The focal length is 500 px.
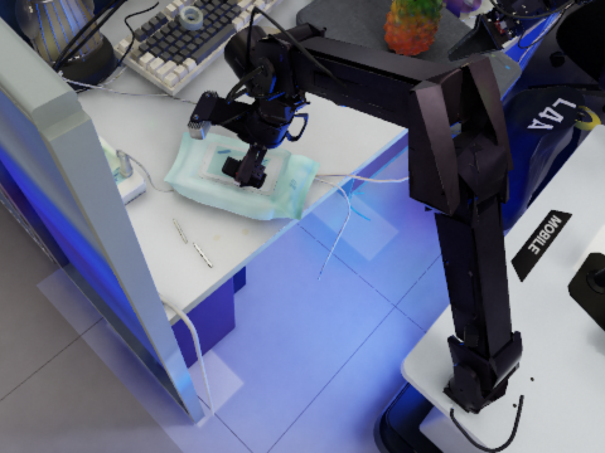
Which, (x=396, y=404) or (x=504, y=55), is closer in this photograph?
(x=504, y=55)

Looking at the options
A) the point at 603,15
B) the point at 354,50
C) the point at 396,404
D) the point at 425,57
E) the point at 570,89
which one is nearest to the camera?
the point at 354,50

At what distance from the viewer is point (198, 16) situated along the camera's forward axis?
959 mm

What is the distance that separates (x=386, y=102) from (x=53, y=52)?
0.671 m

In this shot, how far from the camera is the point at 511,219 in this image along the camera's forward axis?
1680mm

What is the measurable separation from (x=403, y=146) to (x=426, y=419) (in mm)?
971

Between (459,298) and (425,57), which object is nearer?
(459,298)

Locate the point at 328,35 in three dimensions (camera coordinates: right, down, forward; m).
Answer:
(0.053, -0.386, 1.017)

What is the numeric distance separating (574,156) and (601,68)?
2.681ft

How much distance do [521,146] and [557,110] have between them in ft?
0.554

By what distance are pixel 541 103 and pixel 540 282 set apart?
0.896 meters

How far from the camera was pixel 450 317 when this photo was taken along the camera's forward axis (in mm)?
762

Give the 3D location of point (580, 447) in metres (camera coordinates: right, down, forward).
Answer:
(0.384, 0.305, 0.686)

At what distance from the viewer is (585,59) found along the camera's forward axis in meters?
1.574

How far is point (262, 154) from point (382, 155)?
40.35 inches

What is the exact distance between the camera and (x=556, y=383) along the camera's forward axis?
0.727 m

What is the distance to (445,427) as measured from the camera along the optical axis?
43.54 inches

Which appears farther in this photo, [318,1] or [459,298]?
[318,1]

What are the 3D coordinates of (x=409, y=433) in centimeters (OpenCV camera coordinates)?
(26.5, 51.4, 124.3)

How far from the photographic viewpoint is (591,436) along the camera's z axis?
27.34 inches

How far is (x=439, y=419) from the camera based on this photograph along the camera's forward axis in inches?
43.72

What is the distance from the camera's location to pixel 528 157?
4.867ft

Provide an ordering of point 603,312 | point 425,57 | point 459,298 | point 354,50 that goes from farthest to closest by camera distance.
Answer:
point 425,57 > point 603,312 > point 459,298 > point 354,50
